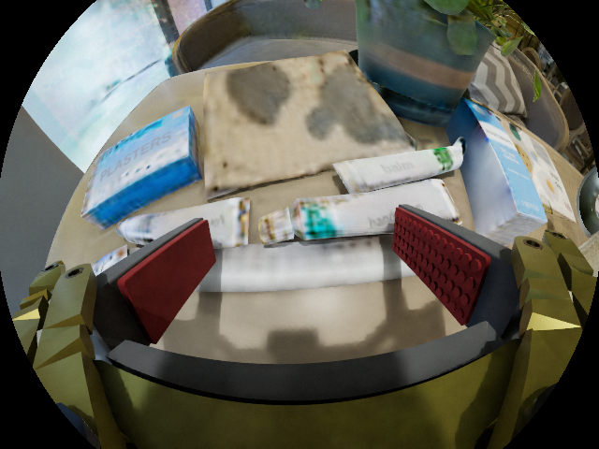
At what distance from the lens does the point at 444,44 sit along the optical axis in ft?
0.289

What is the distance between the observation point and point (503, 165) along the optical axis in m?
0.082

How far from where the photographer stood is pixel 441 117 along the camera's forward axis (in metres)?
0.140

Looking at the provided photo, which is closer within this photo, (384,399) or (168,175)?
(384,399)

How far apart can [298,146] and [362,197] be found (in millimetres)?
56

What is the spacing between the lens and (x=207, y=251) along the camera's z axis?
8.6 cm

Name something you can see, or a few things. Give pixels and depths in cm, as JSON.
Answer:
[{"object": "flat beige square", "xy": [325, 101], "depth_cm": 13.7}, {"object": "white tube", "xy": [359, 173], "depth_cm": 11.7}]

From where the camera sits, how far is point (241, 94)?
124 millimetres

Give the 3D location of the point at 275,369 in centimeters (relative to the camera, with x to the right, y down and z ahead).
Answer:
(-0.3, 1.5, 1.8)

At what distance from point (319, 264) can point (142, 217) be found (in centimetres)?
11.4

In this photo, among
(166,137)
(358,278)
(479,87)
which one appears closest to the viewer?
(358,278)

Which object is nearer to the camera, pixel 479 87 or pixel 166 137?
pixel 166 137

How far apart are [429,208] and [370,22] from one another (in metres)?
0.160

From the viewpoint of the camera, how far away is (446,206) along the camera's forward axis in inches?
4.38

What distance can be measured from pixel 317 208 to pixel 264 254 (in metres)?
0.036

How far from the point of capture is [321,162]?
0.431 ft

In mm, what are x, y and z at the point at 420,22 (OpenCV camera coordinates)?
(88, -147, 82)

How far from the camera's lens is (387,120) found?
0.134 metres
